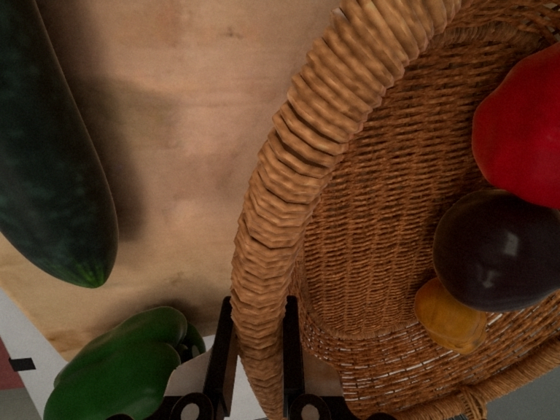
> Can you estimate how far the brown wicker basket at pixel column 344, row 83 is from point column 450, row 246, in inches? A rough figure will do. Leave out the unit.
6
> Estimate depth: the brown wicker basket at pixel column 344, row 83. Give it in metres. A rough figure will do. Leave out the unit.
0.05
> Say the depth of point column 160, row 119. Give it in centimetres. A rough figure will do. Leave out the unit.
13
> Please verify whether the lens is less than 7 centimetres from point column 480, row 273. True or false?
False.
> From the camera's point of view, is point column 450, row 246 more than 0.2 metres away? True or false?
False.
